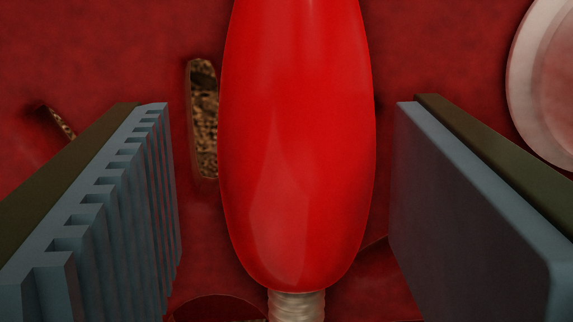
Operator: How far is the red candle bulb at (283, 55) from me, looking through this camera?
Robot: Maybe 6.8 centimeters.
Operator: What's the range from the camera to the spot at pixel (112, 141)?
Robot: 6.1 centimeters or so.
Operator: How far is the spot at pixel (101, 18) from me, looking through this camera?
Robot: Depth: 8.8 centimeters.
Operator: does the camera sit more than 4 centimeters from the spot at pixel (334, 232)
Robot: yes
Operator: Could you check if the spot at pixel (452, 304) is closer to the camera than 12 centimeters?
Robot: yes
